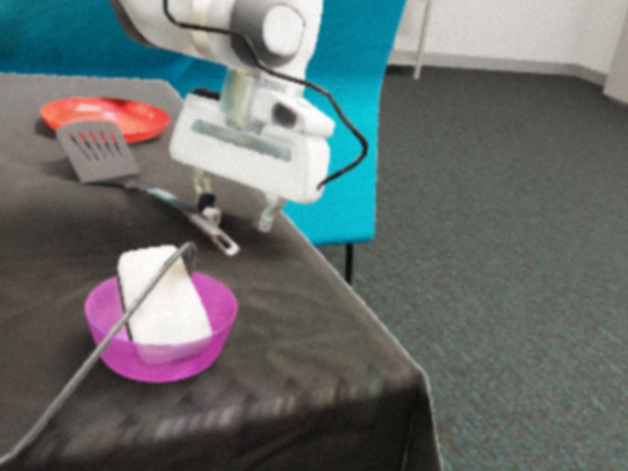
The distance from the spatula at x=87, y=173 to the spot at x=4, y=44 is fifty-four centimetres.
The difference in camera distance, the spot at x=478, y=230 minus the spatula at x=87, y=173, is one hundred forty-five centimetres.
The actual distance between the spot at x=478, y=230 and the spot at x=448, y=290 is close to forty-nine centimetres.
distance from the spot at x=348, y=34 to the spot at x=283, y=69 is roughly eighty-two centimetres
The spot at x=4, y=44 is at a depth of one hundred twenty-seven centimetres.
The distance between the lens and the spot at x=283, y=69 is seventy-three centimetres.
The straight-line distance between the spot at x=593, y=233 and the spot at x=129, y=272 is two hundred twenty-one centimetres.
